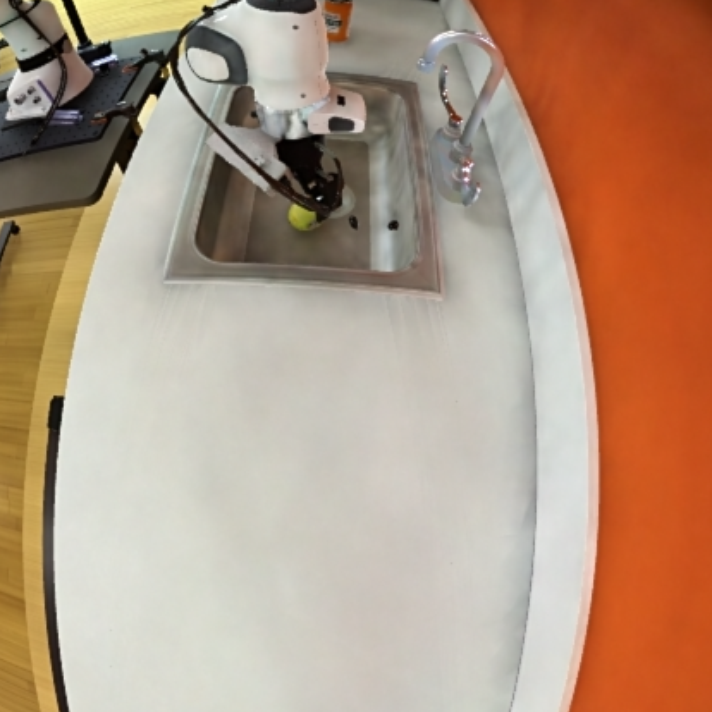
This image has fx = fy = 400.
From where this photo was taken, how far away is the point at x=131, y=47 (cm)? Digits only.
68.1

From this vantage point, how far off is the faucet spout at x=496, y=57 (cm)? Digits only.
37.0

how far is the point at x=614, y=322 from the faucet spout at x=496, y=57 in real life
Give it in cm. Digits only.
33.5

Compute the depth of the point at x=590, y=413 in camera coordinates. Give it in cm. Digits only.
37.7

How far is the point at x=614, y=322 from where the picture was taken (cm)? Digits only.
36.0

